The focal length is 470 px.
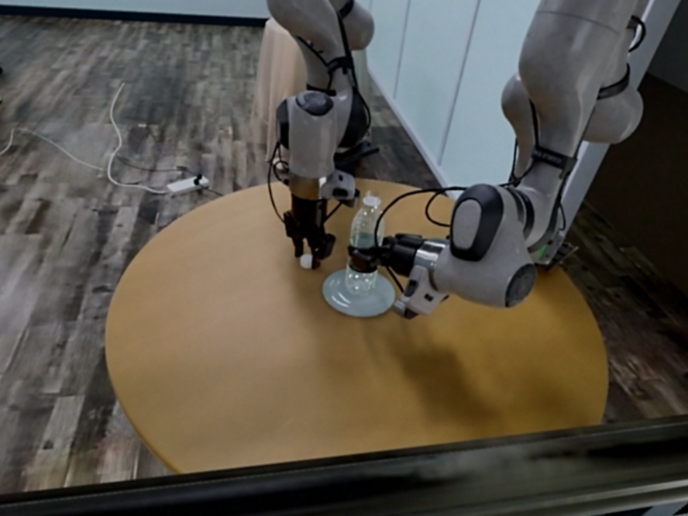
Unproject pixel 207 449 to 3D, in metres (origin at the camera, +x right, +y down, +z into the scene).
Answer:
(-0.208, 0.292, 0.683)

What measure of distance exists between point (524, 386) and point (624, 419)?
1209 mm

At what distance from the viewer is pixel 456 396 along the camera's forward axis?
0.803 meters

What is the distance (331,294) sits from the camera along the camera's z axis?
0.980 metres

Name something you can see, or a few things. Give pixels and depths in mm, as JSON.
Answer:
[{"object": "white plate", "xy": [378, 301], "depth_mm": 970}]

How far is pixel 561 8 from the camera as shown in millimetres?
582

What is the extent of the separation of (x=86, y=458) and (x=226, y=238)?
918mm

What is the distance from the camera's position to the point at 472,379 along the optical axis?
2.746ft

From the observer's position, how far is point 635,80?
1599mm

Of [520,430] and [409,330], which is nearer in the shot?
[520,430]

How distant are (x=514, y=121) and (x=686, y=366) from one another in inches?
65.89

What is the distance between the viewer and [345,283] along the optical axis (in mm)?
1007

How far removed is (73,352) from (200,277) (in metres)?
1.094

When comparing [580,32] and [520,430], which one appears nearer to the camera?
[580,32]

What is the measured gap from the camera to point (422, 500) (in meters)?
0.421

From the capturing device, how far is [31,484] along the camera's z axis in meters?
1.342

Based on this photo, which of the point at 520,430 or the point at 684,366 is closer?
the point at 520,430

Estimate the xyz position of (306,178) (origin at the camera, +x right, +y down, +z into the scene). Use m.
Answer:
(-0.071, -0.145, 0.887)
